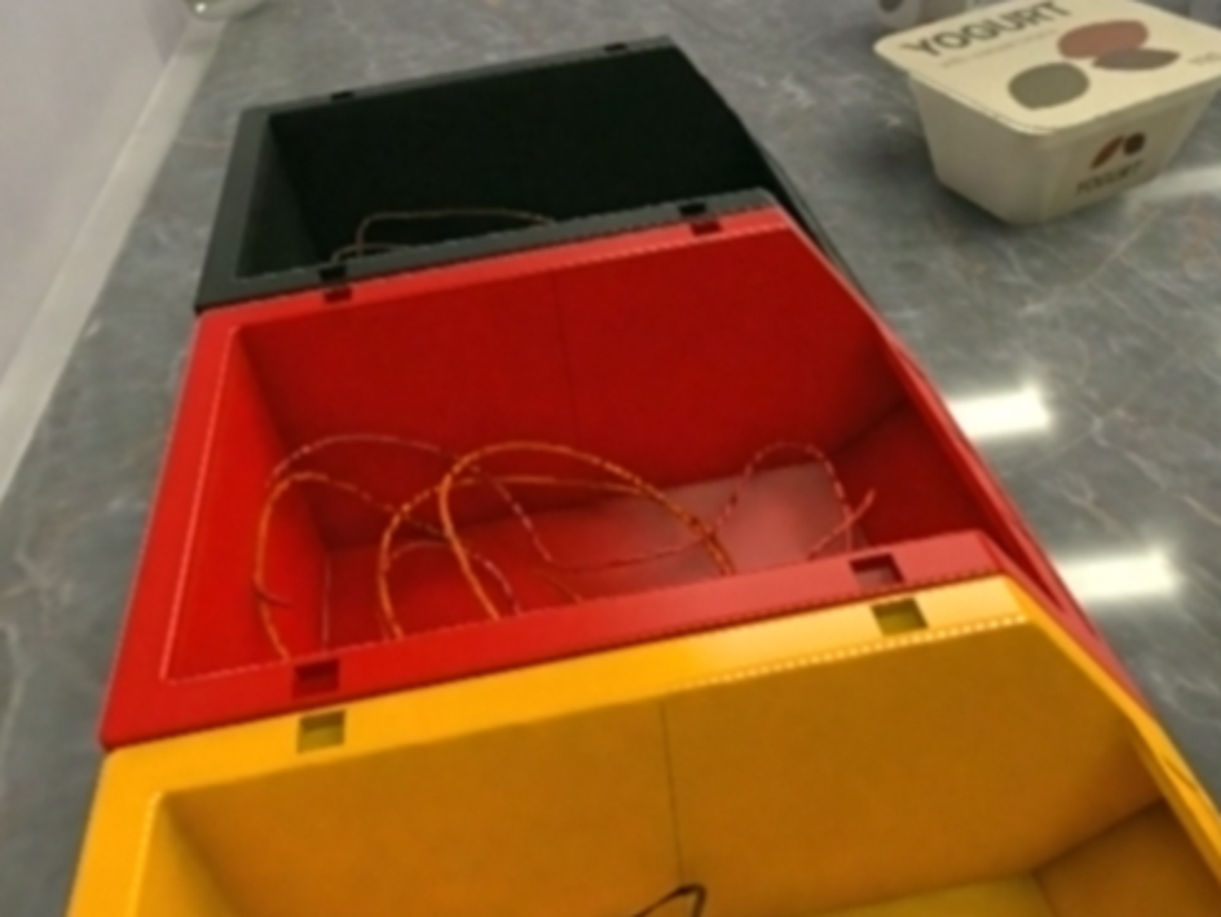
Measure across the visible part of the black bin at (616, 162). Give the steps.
Actual size ~ 17.0 cm
Opposite edges: (223, 171), (795, 186)
Apparent size = sqrt((795 - 223)**2 + (186 - 171)**2) = 572 px
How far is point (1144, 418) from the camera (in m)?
0.302
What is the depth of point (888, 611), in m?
0.166
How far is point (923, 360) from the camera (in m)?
0.333
